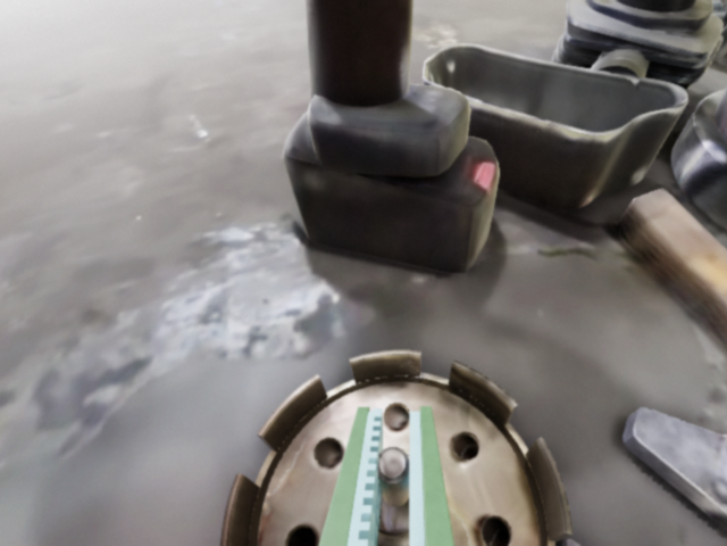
How big a vertical shift, in the end effector's frame, aims the gripper at the grey open metal box @ <558, 141>?
Options: down by 9.0 cm | up by 9.0 cm
-> up by 9.0 cm
Please report the left/right offset of the pliers @ <658, 439> from the gripper.
Options: left by 11.9 cm | right by 11.9 cm
-> right by 11.9 cm
Horizontal alignment with the grey open metal box @ <558, 141> requires moving which way, left or right?
Options: left | right
-> right
Determine whether the gripper is lined up with the cordless drill @ <393, 192> to a tolerance of 3 cm.
Options: No | Yes
-> No
Looking down the gripper's axis, how far ahead of the tips is the pliers @ <658, 439>?
Options: 3.1 cm | 5.3 cm
-> 5.3 cm
What is the projected distance from the fingertips to the grey open metal box @ <558, 141> along the approach direction?
Options: 38.5 cm | 17.7 cm
-> 17.7 cm
